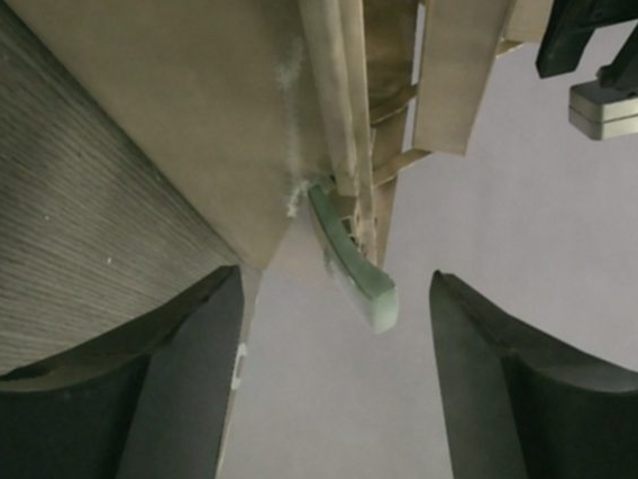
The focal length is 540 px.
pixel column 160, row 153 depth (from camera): 0.24 m
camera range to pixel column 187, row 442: 0.10 m
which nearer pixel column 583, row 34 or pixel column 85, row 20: pixel column 85, row 20
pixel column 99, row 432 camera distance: 0.07 m
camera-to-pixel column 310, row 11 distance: 0.11 m
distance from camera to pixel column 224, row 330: 0.13 m
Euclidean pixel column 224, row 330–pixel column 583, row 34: 0.25 m
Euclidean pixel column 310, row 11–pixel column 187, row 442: 0.09 m
